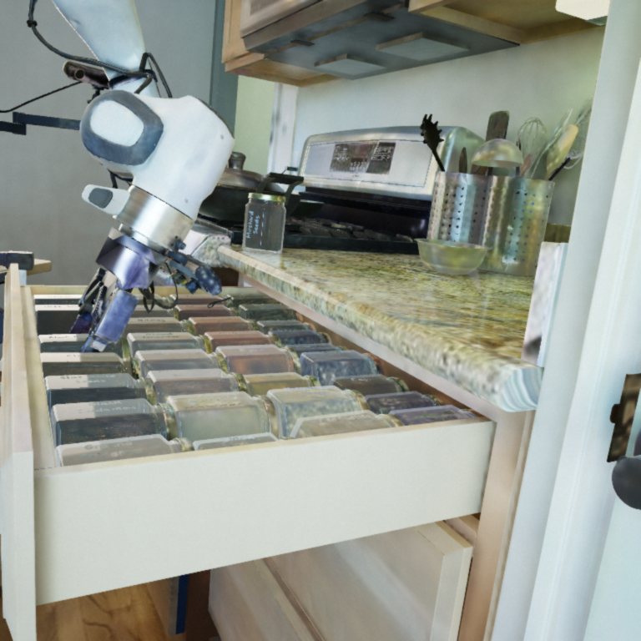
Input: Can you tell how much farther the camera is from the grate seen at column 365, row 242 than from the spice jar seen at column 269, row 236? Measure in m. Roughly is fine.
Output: 0.2 m.
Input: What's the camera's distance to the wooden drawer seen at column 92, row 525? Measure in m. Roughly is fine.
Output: 0.4 m.
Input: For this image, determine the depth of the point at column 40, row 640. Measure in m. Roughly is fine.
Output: 1.4 m.
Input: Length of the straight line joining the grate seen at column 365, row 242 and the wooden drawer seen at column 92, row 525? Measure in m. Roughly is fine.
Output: 1.0 m.
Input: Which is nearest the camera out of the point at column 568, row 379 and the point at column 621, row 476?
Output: The point at column 621, row 476.
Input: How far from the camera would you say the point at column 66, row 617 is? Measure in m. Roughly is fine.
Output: 1.4 m.
